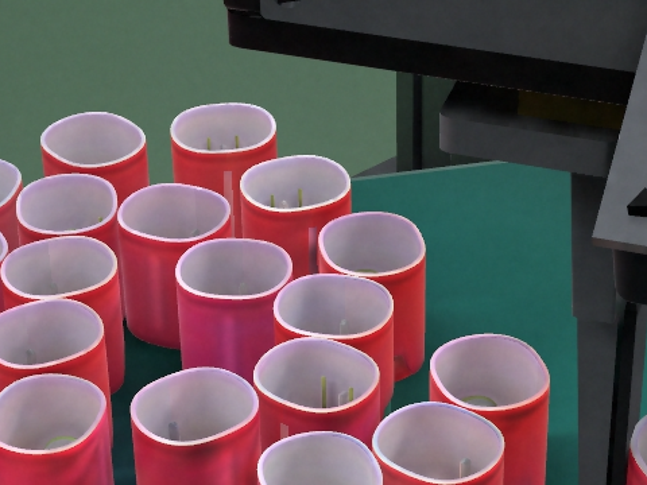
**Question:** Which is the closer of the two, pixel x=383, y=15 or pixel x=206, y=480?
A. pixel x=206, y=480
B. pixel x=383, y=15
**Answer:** B.

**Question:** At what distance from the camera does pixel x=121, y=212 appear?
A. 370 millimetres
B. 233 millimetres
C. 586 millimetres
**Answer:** C.

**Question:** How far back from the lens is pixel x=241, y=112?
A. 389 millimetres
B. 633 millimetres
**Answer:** B.

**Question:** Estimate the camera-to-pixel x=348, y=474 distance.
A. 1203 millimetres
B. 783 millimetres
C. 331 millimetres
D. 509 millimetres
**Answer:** D.

